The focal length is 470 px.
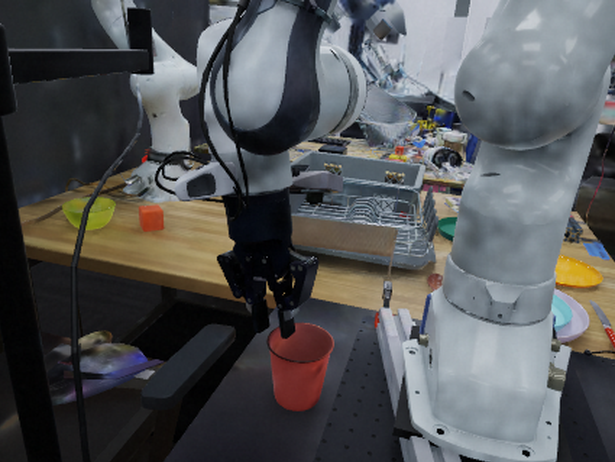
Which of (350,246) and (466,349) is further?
(350,246)

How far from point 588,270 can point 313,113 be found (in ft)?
3.322

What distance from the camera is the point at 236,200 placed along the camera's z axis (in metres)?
0.516

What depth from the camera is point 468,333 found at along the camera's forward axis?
48.7 cm

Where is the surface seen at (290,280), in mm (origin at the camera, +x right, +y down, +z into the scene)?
(-21, 59, 567)

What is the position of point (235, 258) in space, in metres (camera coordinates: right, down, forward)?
(-0.090, 0.034, 0.589)

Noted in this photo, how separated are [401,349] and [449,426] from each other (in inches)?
5.43

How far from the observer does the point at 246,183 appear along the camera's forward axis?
42.2 centimetres

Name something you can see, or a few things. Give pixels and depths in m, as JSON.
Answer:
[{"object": "red cup", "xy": [298, 381], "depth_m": 0.551}, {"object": "table knife", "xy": [602, 319], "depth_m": 0.915}, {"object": "dish rack", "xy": [311, 220], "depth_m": 1.014}, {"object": "orange block", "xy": [152, 222], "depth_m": 1.187}]

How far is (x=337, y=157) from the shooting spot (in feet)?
5.236

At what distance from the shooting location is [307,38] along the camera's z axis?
1.166ft

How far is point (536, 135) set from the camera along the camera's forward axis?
0.381m

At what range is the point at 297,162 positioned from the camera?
1.466 metres

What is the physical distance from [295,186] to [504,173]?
23.3 centimetres

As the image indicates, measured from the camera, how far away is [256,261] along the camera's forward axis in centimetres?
56.0

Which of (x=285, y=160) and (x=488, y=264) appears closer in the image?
(x=488, y=264)

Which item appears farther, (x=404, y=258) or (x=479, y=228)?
(x=404, y=258)

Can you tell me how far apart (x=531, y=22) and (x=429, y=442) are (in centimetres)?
39.2
